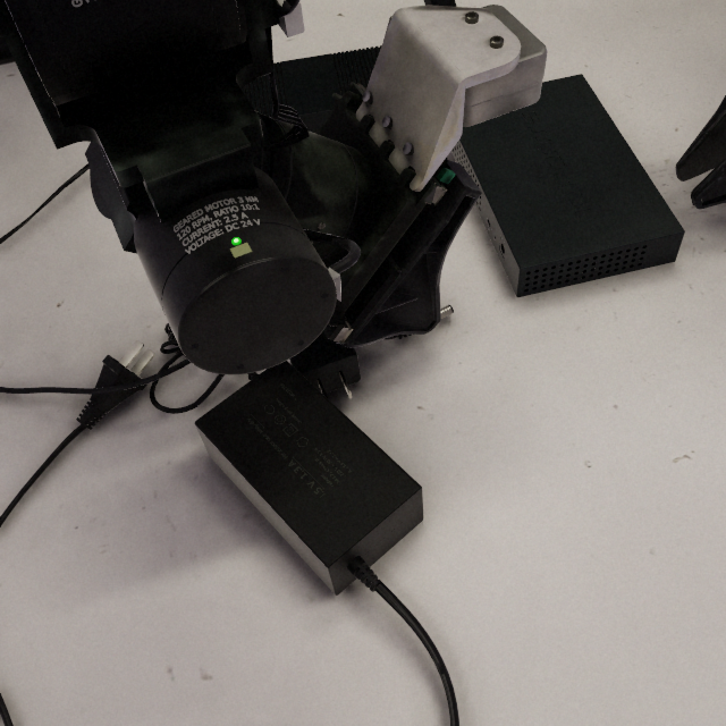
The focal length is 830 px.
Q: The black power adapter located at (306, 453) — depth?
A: 40.0 centimeters
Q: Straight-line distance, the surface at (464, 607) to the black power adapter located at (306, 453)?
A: 10.3 centimeters
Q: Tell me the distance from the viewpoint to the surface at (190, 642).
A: 38.7 centimeters
